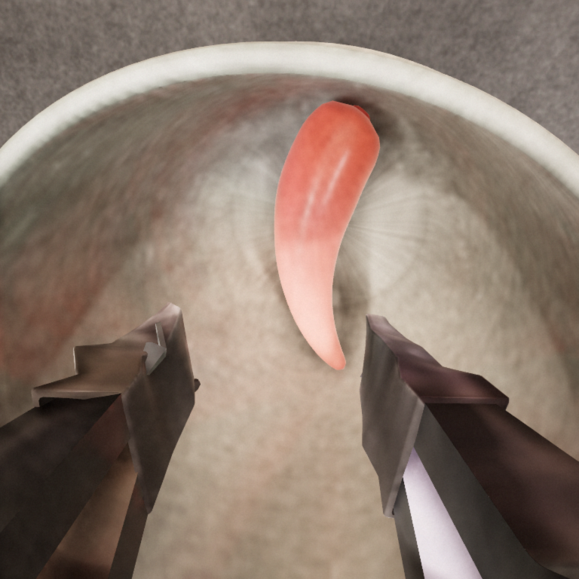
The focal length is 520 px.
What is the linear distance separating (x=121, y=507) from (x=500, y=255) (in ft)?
0.318

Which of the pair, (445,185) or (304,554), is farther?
(445,185)

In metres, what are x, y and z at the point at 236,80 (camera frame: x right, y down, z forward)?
(-0.010, -0.039, 0.096)

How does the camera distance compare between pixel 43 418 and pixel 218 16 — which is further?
pixel 218 16

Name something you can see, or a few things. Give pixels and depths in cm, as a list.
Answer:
- red chile [317,175]: 12.0 cm

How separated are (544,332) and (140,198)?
0.304 ft

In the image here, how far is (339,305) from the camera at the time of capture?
0.169 metres

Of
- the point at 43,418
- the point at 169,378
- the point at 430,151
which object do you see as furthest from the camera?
the point at 430,151

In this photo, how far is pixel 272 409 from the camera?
14.7cm

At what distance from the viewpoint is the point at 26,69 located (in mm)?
154

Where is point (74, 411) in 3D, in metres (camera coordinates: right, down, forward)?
(-0.026, 0.015, 0.064)

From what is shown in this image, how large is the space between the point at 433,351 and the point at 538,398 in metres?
0.043

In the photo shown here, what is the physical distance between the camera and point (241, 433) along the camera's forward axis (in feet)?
0.453

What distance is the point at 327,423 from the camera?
14.4cm

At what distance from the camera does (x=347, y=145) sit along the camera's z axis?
118 millimetres

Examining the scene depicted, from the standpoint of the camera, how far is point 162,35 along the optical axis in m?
0.144

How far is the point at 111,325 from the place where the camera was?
0.401 ft

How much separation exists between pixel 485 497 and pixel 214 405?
0.335 ft
